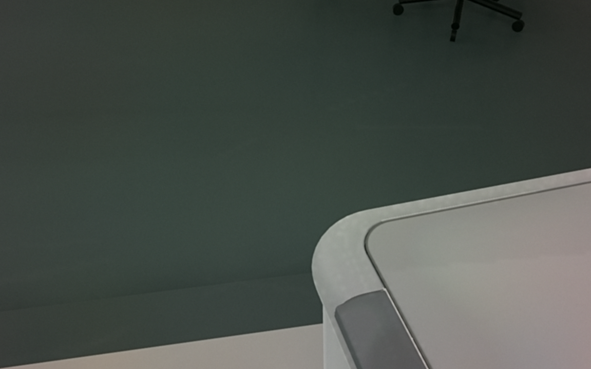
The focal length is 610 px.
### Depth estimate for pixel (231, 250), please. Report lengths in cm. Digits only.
179.7

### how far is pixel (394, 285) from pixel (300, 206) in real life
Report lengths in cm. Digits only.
169.4

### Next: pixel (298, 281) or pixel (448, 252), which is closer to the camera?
pixel (448, 252)

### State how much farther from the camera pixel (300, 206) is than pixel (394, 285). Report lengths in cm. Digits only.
169.3

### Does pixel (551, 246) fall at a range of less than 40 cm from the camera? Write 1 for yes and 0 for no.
1

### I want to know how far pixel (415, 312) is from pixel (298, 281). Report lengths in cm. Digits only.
147.5

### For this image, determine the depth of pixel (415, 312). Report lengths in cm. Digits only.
25.2

